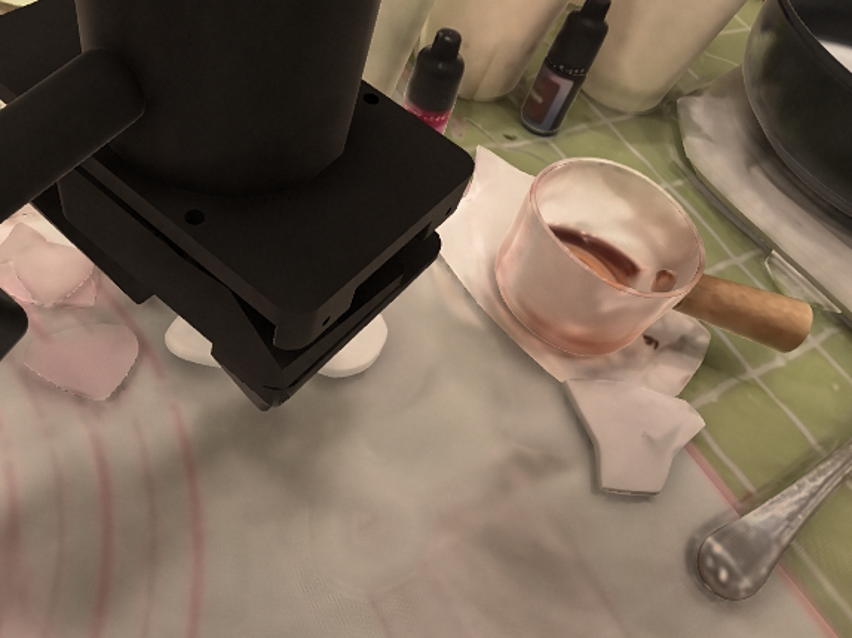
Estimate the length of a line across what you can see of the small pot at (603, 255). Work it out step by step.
True size ≈ 6.0 cm
Opposite edges: (592, 355), (696, 226)
Size in the image = √((696 - 592)² + (355 - 226)²) = 166 px
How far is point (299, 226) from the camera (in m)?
0.143
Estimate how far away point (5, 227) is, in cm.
25.3
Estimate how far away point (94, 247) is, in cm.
20.4
